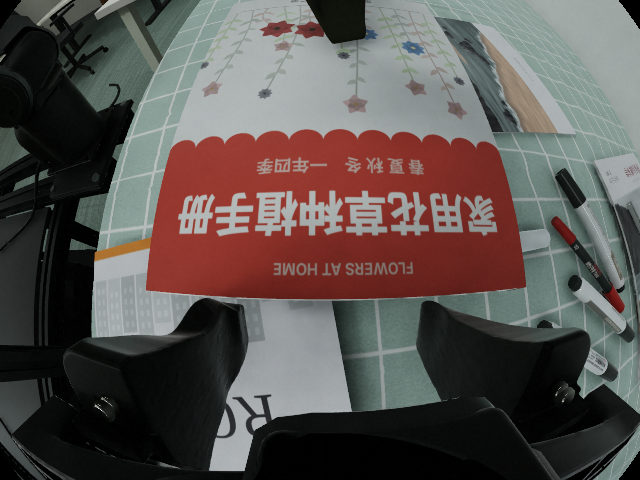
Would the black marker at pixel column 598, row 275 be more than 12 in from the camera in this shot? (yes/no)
no
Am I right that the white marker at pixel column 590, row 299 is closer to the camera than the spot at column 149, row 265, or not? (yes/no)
no
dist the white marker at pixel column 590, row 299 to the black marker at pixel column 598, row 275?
Straight line: 1.3 in.
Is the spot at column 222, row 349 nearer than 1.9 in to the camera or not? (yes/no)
no
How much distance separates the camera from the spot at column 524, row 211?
Around 6.6 in.
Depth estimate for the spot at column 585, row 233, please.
Roughly 6.4 in from the viewpoint.
